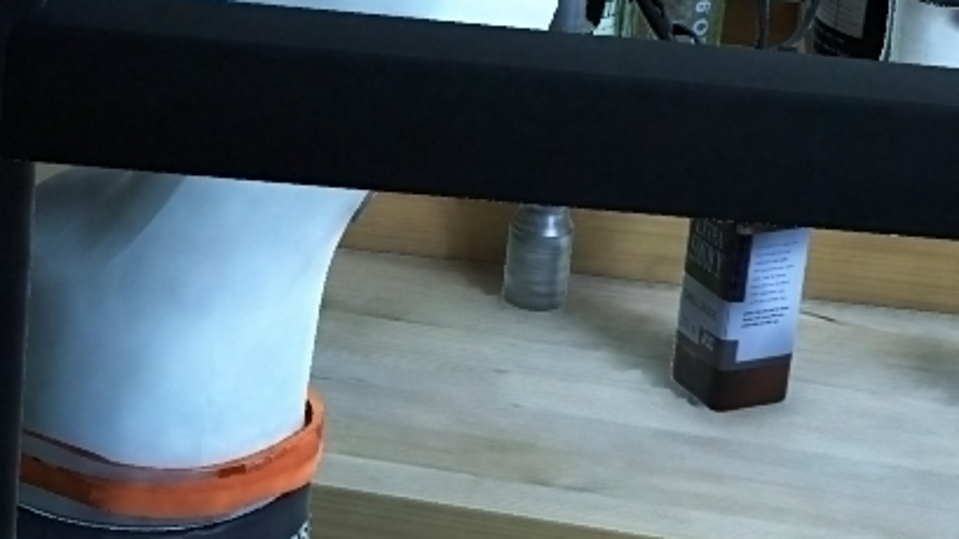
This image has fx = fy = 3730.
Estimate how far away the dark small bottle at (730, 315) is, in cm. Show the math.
Physical size: about 5.0 cm
Endpoints: (678, 308), (797, 324)
Apparent size = sqrt((797 - 678)^2 + (324 - 308)^2) = 120 px
Distance = focal length * physical size / apparent size = 3730 * 5.0 / 120 = 155.4 cm
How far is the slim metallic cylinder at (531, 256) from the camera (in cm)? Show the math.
Physical size: about 2.7 cm
Endpoints: (506, 254), (569, 261)
Apparent size = sqrt((569 - 506)^2 + (261 - 254)^2) = 63 px
Distance = focal length * physical size / apparent size = 3730 * 2.7 / 63 = 159.9 cm
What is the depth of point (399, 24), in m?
0.564
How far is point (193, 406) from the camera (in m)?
1.199
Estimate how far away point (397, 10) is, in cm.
112.4
